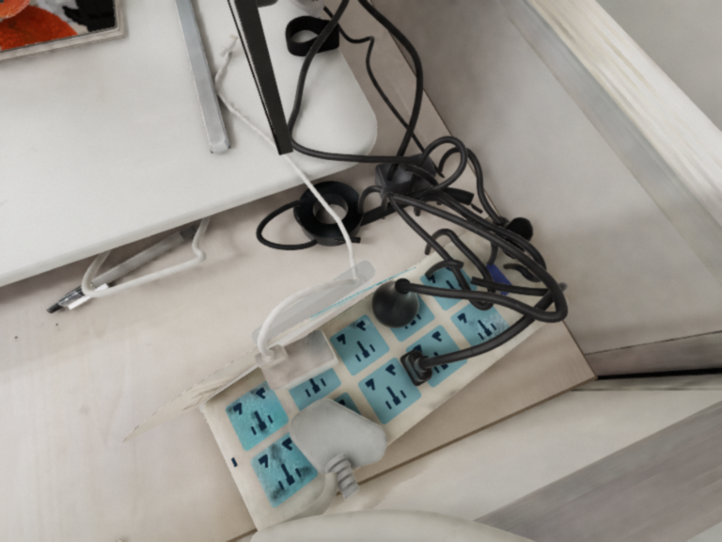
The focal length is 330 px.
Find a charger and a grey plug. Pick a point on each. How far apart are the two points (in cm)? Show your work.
Charger: at (295, 366), depth ≈ 20.4 cm
Grey plug: at (325, 423), depth ≈ 20.9 cm
Gap across the image ≈ 4.2 cm
Depth gap = 20.9 - 20.4 = 0.5 cm
Total distance = sqrt(gap across the image^2 + depth gap^2) = sqrt(4.2^2 + 0.5^2) = 4.2 cm
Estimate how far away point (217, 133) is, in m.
0.27
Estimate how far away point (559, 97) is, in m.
0.22
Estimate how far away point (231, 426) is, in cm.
23.0
